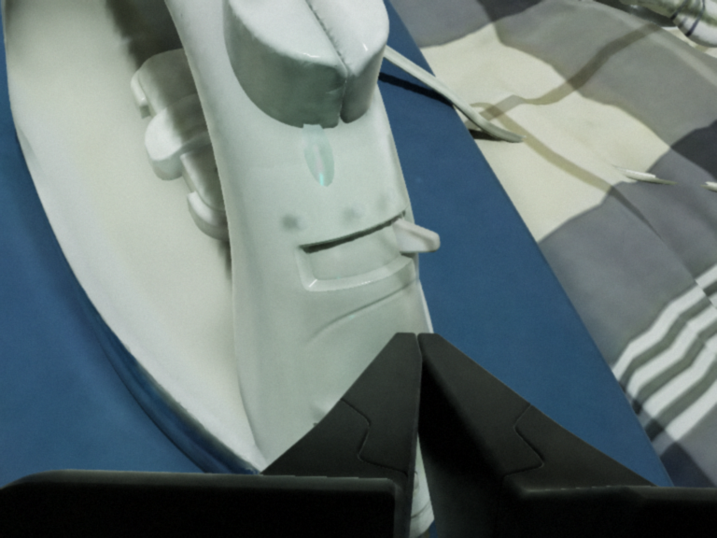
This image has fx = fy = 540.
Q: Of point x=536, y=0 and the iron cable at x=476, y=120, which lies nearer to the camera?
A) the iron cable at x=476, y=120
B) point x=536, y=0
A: A) the iron cable at x=476, y=120
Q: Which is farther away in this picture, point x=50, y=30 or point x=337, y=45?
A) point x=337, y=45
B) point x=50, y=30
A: B) point x=50, y=30
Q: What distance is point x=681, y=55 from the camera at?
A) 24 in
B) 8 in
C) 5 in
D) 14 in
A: D) 14 in
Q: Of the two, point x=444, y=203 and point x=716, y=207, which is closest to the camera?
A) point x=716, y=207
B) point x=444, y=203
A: B) point x=444, y=203
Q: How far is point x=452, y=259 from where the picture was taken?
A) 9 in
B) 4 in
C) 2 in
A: A) 9 in
